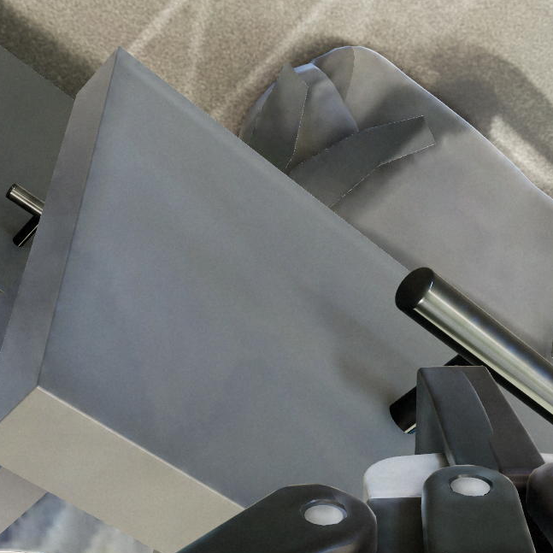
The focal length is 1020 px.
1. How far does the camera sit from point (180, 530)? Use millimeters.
That's 194 millimeters.
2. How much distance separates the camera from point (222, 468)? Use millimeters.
It's about 193 millimeters away.
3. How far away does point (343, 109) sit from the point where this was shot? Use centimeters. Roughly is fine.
About 93 centimeters from the camera.
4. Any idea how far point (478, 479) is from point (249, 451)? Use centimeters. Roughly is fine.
My estimate is 9 centimeters.
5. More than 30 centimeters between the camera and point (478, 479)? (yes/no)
No.
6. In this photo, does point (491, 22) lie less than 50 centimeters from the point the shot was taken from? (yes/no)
No.
